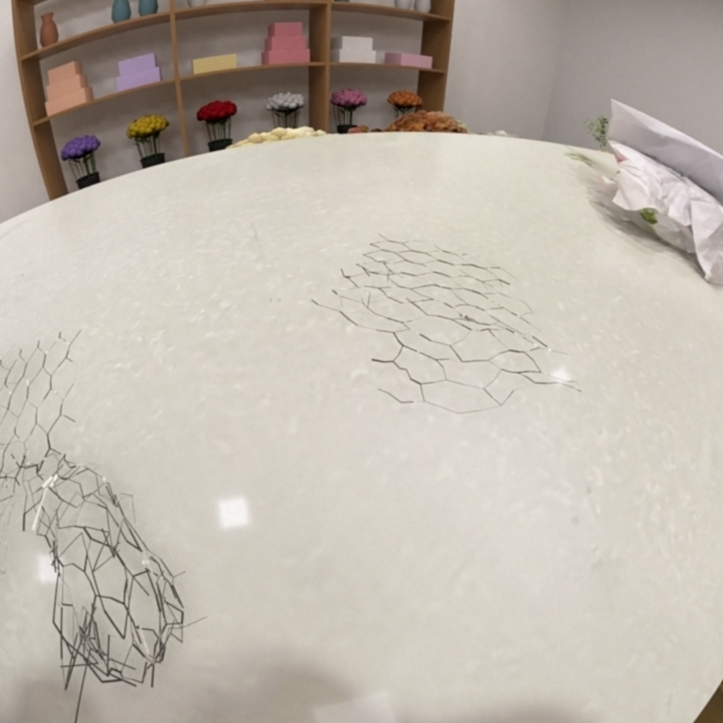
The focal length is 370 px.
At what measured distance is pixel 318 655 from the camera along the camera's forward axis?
0.290 ft

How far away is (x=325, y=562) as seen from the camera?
111mm

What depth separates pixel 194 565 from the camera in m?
0.10

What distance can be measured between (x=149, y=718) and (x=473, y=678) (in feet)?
0.34

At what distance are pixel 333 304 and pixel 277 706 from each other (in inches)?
7.43

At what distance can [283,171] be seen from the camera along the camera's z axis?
1.235 feet

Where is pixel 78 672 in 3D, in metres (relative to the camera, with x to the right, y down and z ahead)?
(-0.096, 0.107, 0.067)

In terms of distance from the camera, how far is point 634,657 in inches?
3.07

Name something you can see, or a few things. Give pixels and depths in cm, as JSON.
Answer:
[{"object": "dark wireframe mesh capsule", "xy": [161, 649], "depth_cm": 7.1}]

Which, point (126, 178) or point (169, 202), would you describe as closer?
point (169, 202)

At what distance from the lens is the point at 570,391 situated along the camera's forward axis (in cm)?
16.8

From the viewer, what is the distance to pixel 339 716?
0.07 meters

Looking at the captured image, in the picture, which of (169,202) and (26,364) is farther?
(169,202)

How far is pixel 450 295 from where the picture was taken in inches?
8.55

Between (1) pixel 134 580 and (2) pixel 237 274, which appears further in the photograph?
(2) pixel 237 274

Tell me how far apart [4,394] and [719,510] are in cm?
39.8

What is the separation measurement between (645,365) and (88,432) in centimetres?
30.9

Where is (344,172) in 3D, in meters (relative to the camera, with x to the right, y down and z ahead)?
(-0.019, -0.210, 0.375)
